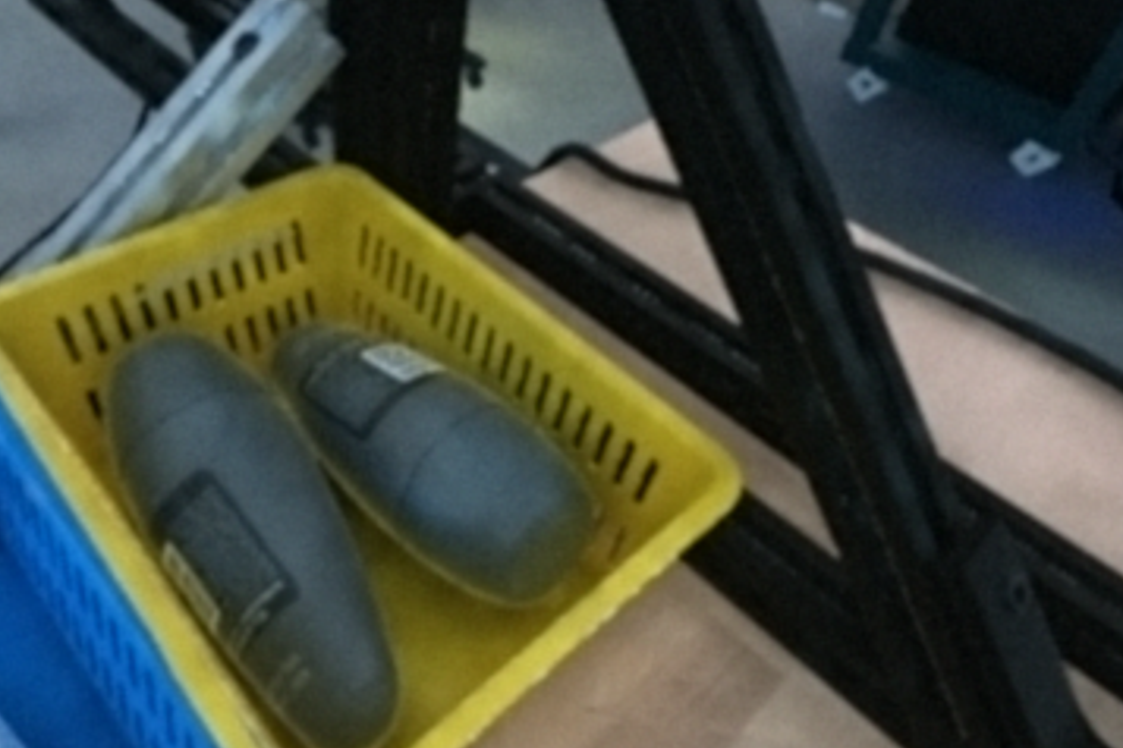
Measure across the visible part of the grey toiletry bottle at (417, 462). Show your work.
Real size ≈ 4.2 cm
Endpoints: (371, 515), (484, 388)
Apparent size = √((484 - 371)² + (515 - 388)²) = 170 px
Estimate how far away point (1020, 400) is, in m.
0.287
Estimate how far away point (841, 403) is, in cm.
16.7
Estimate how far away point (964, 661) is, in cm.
17.4
